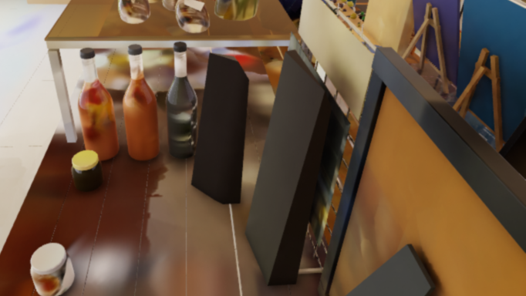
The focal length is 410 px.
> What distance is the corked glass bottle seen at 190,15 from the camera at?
979 mm
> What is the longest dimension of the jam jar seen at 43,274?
92 mm
